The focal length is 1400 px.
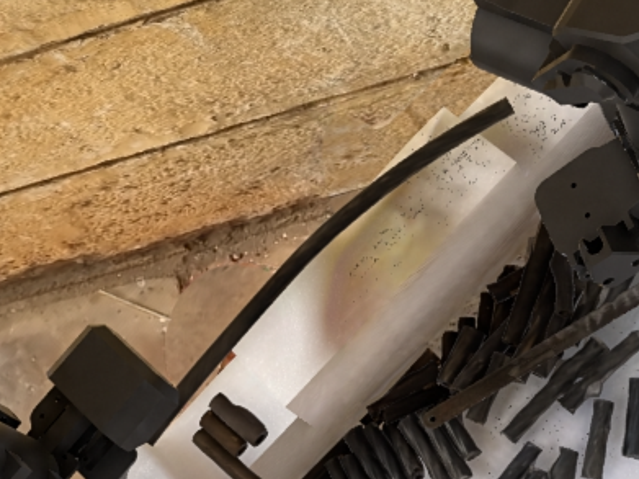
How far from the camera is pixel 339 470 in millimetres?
908

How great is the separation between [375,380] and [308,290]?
9.5 centimetres

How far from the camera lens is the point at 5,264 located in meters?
1.414

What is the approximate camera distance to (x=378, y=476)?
0.897 meters

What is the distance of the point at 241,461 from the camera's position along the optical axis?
0.843 meters

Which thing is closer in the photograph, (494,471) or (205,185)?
(494,471)

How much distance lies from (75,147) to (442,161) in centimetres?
45.4

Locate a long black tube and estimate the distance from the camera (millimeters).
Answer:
(443, 147), 832 millimeters

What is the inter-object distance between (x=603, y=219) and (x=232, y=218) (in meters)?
0.718

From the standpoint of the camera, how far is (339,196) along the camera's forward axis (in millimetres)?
1392

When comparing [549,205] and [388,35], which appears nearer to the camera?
[549,205]

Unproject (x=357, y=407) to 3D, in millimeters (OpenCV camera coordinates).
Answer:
(24, 109, 913)

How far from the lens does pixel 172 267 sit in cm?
145.8

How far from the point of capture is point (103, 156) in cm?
121.7

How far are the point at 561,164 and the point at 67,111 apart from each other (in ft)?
1.443

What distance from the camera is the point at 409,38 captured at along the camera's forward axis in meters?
1.112

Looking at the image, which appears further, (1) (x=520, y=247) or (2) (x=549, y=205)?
(1) (x=520, y=247)

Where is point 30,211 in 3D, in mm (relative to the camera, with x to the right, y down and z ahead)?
(-271, -26, 1304)
